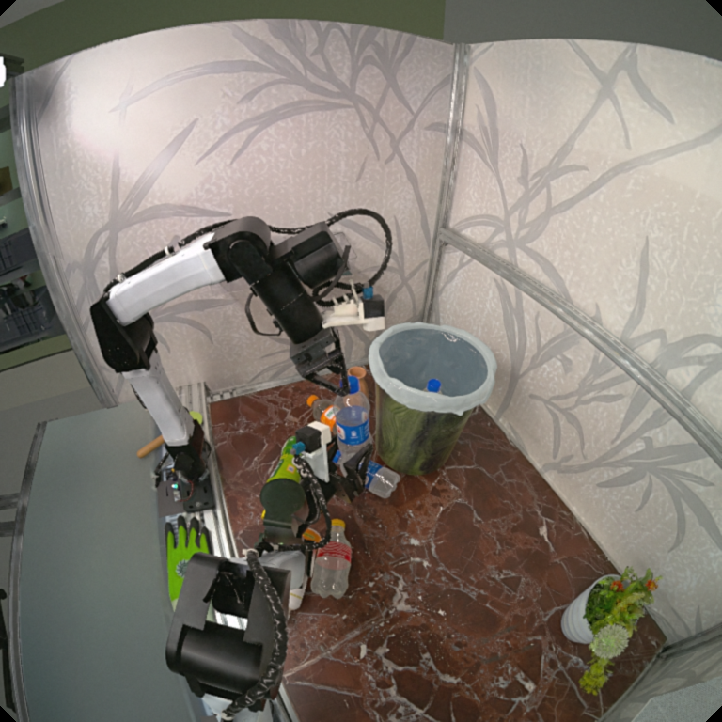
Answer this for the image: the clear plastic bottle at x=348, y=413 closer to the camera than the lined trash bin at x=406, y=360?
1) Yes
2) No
1) Yes
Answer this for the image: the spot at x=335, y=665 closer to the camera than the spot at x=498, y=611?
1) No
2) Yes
2) Yes
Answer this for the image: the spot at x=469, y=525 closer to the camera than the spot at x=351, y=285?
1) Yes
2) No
2) No
